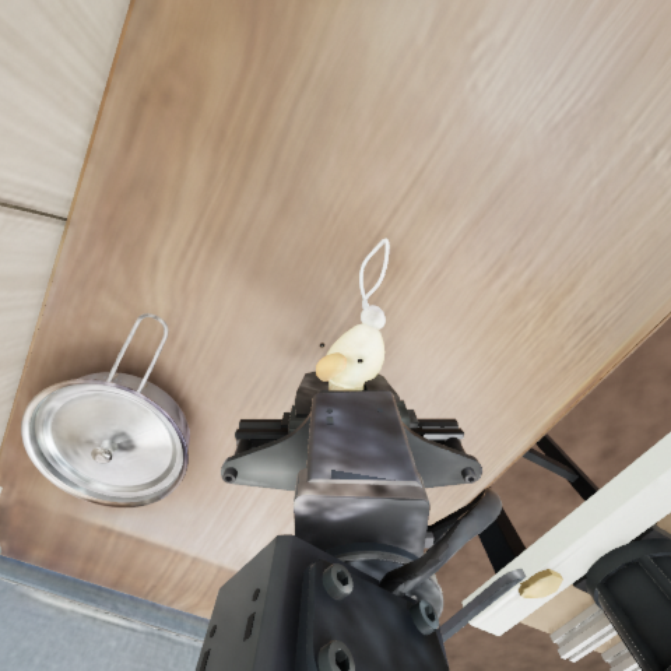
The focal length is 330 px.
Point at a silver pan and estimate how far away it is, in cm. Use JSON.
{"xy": [182, 428], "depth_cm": 22.9}
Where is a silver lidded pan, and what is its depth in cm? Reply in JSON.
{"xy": [95, 422], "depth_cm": 21.9}
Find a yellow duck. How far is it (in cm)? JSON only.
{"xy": [347, 364], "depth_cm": 16.4}
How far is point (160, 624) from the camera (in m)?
0.322
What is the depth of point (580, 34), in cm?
16.2
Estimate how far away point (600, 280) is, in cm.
20.9
